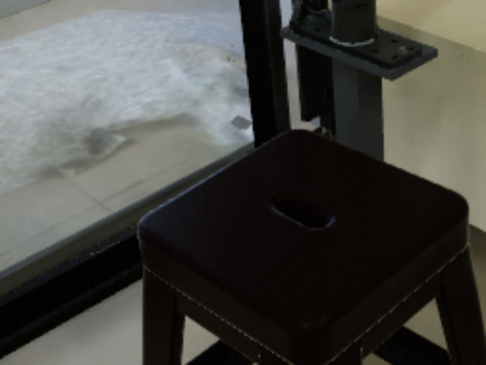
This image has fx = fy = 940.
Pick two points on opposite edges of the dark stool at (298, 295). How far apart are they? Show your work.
Actual size ≈ 37.2 cm
Edge pixels: (142, 295), (477, 295)
Size in pixels = 477 − 142 = 335 px
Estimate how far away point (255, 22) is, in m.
1.642
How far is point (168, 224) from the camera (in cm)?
101.4
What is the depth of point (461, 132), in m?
1.399
